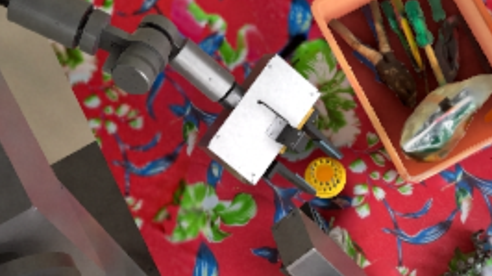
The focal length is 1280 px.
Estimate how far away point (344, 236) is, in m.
1.71
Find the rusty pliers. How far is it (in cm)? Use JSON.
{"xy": [394, 75], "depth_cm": 173.0}
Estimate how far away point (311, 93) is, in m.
1.67
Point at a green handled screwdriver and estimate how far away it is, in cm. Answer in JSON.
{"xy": [422, 36], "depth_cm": 173.6}
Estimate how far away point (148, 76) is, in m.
1.55
